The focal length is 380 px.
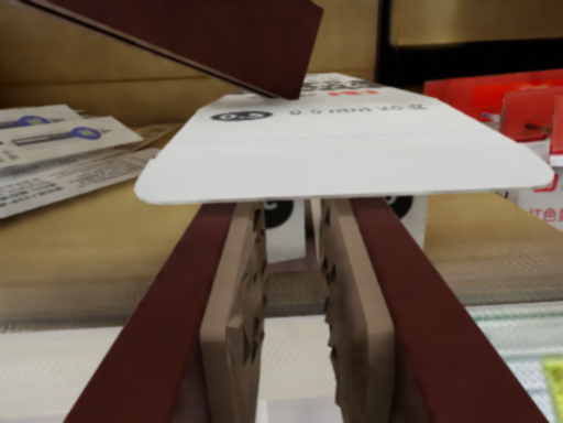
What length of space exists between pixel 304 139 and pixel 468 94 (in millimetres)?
264

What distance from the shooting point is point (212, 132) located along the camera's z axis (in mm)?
67

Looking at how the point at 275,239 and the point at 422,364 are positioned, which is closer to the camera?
the point at 422,364

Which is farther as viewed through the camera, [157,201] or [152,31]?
[152,31]

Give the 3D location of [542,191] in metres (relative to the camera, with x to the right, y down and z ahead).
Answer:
(0.146, -0.011, 0.211)

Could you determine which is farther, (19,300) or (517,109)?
(517,109)

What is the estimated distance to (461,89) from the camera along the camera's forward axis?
0.900 feet

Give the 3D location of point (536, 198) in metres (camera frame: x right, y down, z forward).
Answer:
(0.143, -0.007, 0.212)

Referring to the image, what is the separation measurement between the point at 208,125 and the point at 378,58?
31.1 centimetres

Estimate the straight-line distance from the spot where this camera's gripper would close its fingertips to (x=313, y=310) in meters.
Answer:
0.028

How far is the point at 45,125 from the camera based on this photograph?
232 mm

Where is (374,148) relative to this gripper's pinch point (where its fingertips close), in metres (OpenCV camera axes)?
(0.011, -0.012, -0.014)

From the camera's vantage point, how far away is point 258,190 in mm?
46

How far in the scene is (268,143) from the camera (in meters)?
0.059

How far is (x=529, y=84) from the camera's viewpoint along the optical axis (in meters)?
0.273

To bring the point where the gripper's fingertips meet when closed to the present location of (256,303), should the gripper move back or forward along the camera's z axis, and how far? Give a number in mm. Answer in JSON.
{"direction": "back", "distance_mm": 20}

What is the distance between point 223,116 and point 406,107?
3.8cm

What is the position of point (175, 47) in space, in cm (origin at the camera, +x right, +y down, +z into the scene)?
(-2.1, -3.3, 7.6)

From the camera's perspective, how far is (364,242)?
40mm

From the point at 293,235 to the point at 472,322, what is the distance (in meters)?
0.071

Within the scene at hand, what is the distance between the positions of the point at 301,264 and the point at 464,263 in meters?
0.043

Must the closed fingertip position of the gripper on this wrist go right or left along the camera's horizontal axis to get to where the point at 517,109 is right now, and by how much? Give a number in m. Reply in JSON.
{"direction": "right", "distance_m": 0.142}

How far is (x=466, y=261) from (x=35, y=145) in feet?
0.726

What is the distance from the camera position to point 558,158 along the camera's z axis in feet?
0.650

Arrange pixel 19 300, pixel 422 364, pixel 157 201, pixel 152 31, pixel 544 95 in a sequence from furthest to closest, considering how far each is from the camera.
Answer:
pixel 544 95 > pixel 19 300 > pixel 152 31 > pixel 157 201 > pixel 422 364

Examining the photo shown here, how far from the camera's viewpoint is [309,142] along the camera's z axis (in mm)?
58

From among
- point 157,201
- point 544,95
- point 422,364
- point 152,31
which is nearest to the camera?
point 422,364
